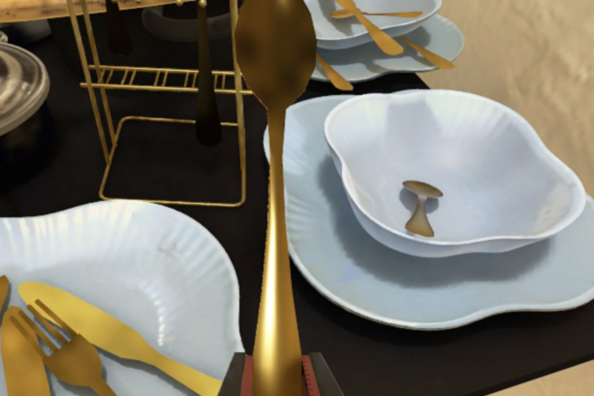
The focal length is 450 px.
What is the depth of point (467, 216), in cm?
36.4
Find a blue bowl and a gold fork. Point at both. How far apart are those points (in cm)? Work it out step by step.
Blue bowl: at (482, 178), depth ~ 37.9 cm
Gold fork: at (85, 361), depth ~ 25.8 cm
Gap in the image plane ~ 31.0 cm
Depth gap = 37.9 - 25.8 = 12.1 cm
Straight-line distance = sqrt(gap in the image plane**2 + depth gap**2) = sqrt(31.0**2 + 12.1**2) = 33.3 cm
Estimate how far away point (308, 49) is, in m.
0.202
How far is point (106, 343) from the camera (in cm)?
26.9
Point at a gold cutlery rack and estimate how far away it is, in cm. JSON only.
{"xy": [203, 4], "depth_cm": 23.2}
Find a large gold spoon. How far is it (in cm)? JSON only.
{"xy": [270, 36], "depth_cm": 20.3}
